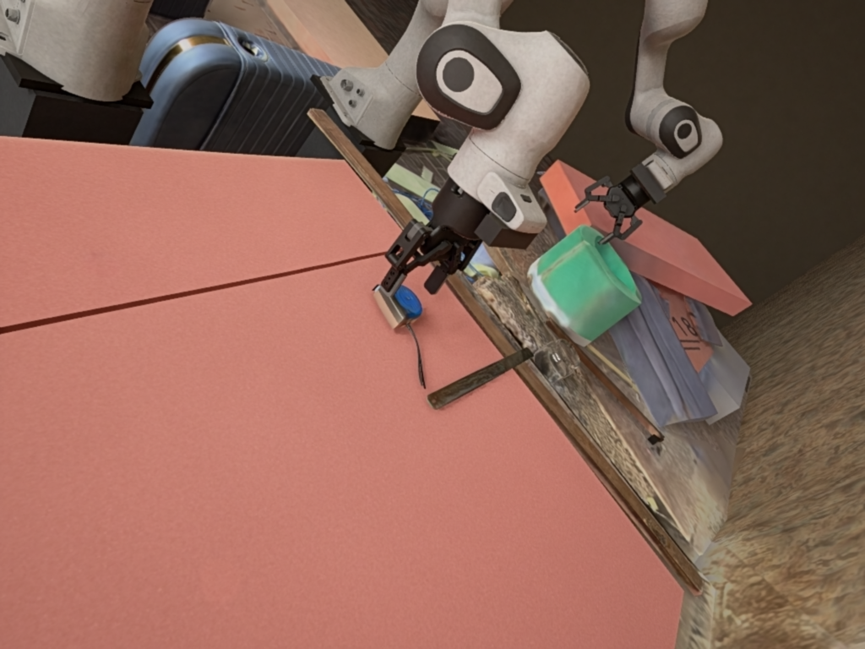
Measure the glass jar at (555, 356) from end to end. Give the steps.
Physical size ~ 7.6 cm
Opposite edges: (546, 343), (568, 375)
Apparent size = sqrt((568 - 546)**2 + (375 - 343)**2) = 39 px
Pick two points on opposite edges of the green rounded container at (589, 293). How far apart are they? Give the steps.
Physical size ~ 22.8 cm
Opposite edges: (553, 246), (613, 325)
Apparent size = sqrt((613 - 553)**2 + (325 - 246)**2) = 99 px
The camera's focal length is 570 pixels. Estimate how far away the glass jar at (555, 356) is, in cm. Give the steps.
Depth = focal length * physical size / apparent size = 570 * 7.6 / 39 = 111.1 cm
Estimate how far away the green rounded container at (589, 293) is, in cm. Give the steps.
Depth = focal length * physical size / apparent size = 570 * 22.8 / 99 = 131.3 cm
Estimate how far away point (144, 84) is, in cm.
161.9
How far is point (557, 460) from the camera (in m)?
0.810
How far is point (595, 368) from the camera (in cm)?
130.1
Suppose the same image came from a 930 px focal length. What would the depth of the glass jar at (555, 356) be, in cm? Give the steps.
Depth = focal length * physical size / apparent size = 930 * 7.6 / 39 = 181.2 cm
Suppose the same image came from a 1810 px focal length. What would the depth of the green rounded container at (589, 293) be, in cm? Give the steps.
Depth = focal length * physical size / apparent size = 1810 * 22.8 / 99 = 416.8 cm
